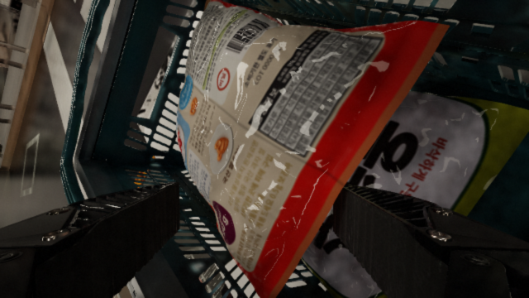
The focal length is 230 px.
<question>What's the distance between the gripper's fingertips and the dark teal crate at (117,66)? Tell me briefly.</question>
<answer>That's about 16.6 centimetres.</answer>
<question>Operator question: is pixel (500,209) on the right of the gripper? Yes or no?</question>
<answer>Yes</answer>
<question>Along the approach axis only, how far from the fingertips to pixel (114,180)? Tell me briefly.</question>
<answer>Roughly 6.0 centimetres.</answer>
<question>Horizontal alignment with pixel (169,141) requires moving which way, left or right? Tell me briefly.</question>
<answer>Left, I think.</answer>
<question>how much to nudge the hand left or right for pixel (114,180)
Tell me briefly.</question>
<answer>For pixel (114,180): 12.3 centimetres left.</answer>
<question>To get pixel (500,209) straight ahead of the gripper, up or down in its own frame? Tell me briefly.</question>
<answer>Go down.</answer>
